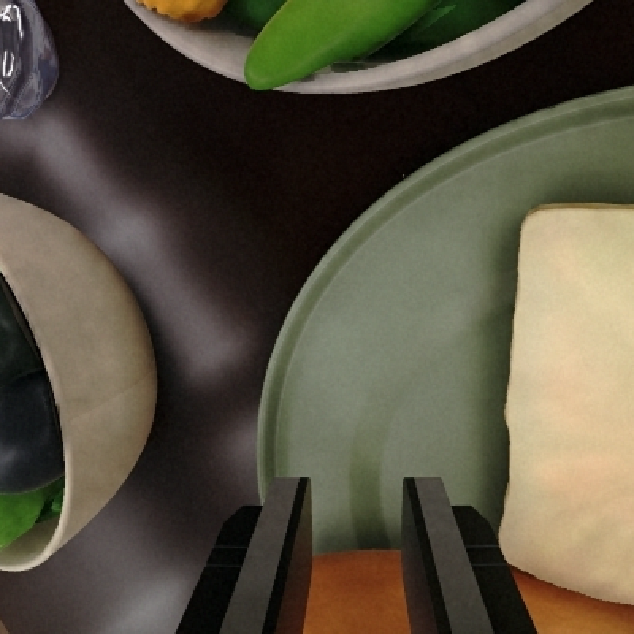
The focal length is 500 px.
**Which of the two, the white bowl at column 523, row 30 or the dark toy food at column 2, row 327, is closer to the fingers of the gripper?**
white bowl

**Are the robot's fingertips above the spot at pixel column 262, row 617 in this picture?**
yes

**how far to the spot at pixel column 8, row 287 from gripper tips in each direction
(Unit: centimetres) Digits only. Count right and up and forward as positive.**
(-11.6, +3.0, +8.7)

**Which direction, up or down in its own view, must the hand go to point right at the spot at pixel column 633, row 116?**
up

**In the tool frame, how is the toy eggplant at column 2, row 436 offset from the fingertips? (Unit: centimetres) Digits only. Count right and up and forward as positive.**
(-11.5, -1.6, +7.1)

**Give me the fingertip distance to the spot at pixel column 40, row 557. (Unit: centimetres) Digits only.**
17.4

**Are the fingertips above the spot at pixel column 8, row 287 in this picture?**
no

